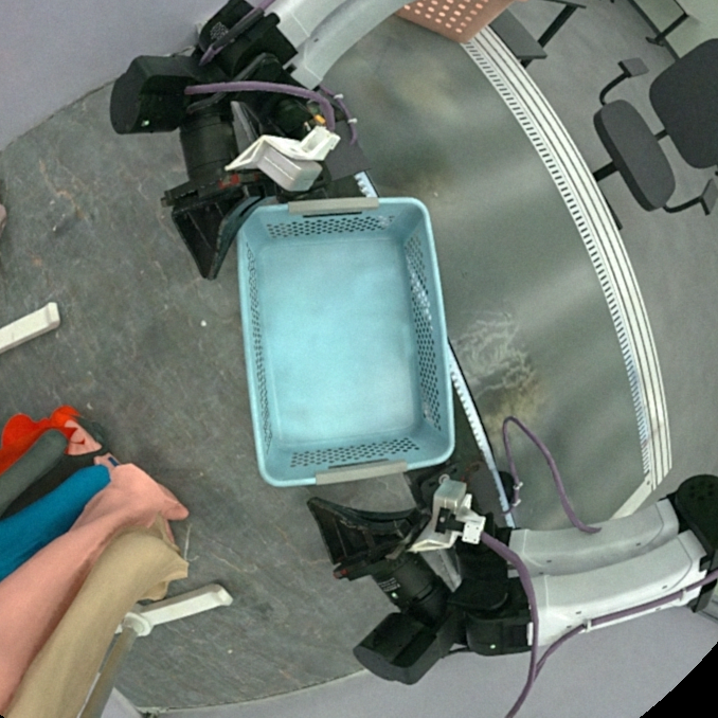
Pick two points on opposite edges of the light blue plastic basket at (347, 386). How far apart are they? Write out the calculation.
Real span ≈ 21.5 cm
Edges: (244, 350), (445, 327)
Span in pixels = √((445 - 244)² + (350 - 327)²) = 202 px
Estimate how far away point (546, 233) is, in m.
0.500
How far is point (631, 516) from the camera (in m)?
0.238
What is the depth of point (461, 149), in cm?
49.9
